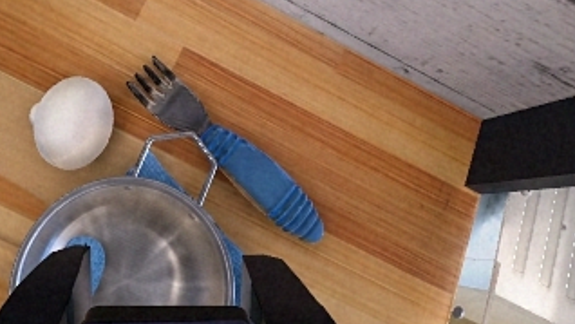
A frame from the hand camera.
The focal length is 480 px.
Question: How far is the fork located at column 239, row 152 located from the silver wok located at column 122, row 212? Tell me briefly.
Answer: Roughly 6.9 cm.

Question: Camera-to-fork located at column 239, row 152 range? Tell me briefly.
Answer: About 25.6 cm from the camera.

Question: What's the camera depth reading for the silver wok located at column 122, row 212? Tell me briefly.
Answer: Roughly 22.9 cm from the viewpoint.

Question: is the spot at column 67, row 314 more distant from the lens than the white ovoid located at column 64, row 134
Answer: no

